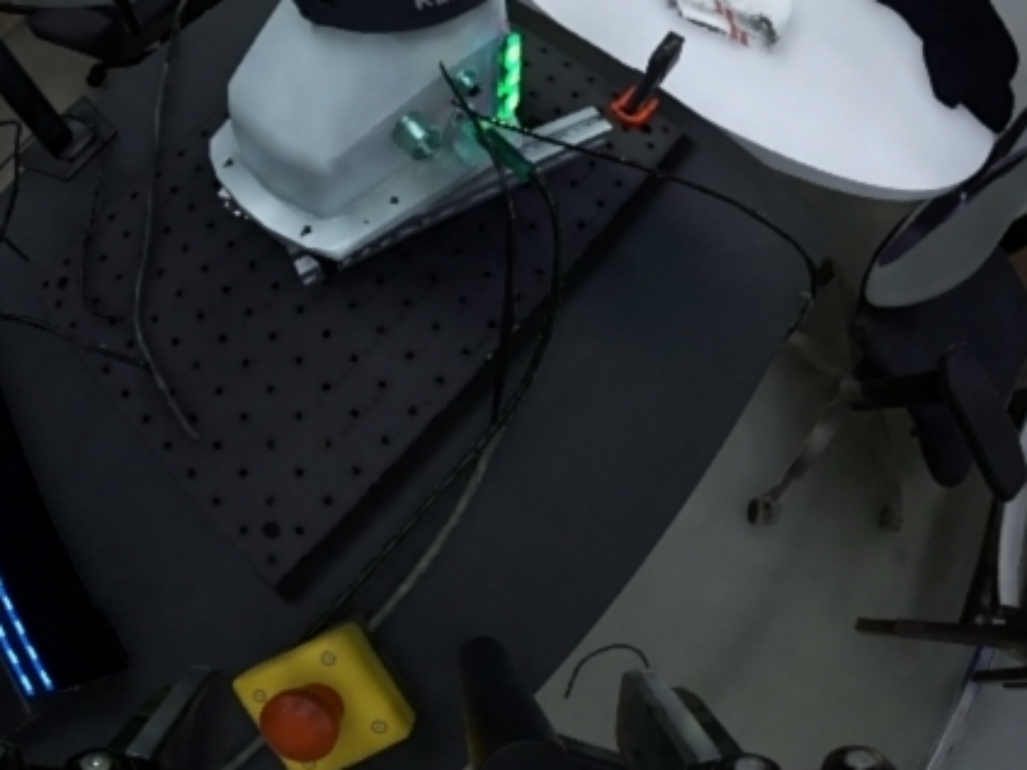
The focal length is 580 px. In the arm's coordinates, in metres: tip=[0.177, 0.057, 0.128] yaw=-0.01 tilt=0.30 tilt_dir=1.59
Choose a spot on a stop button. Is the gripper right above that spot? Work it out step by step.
Stop button: pixel (311, 722)
Where the gripper would land: (433, 592)
Error right in the image ~ -0.055 m
Error up in the image ~ -0.058 m
Image right, in the arm's axes = (cos(yaw), sin(yaw)) = (cos(-0.01), sin(-0.01)) = (1.000, -0.010)
Image up, in the arm's axes = (-sin(yaw), cos(yaw)) = (0.010, 1.000)
Move = error right * image right + error up * image up = -0.055 * (1.000, -0.010) + (-0.058) * (0.010, 1.000) = (-0.056, -0.057) m
Target = tip + move = (0.177, 0.057) + (-0.056, -0.057) = (0.121, 0.000) m
Length of the move = sqrt((-0.056)**2 + (-0.057)**2) = 0.080 m
Lined up (within 0.02 m)? 0.080 >= 0.02, so no
